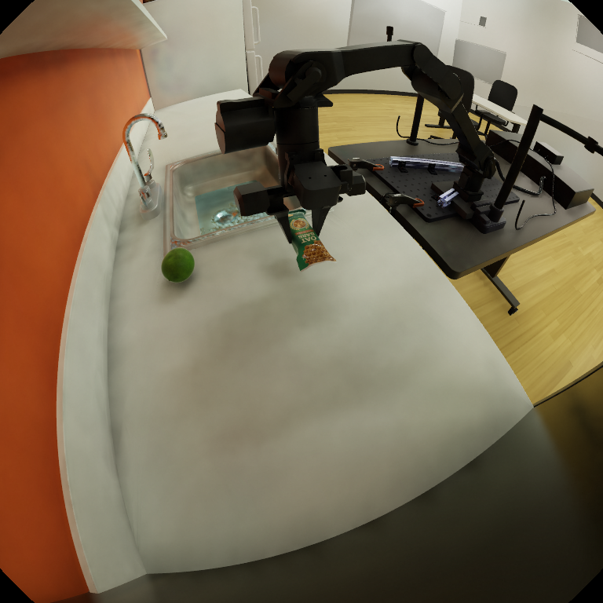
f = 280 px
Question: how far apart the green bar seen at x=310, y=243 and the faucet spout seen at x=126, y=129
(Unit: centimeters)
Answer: 49.4 centimetres

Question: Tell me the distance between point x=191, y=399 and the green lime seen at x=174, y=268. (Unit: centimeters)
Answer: 20.9 centimetres

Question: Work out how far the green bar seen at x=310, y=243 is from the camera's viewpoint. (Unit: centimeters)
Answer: 40.1 centimetres

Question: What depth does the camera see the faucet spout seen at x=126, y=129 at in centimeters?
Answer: 43.9 centimetres

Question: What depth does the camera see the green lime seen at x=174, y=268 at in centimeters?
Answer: 41.8 centimetres

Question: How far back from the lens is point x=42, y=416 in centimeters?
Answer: 19.0 centimetres

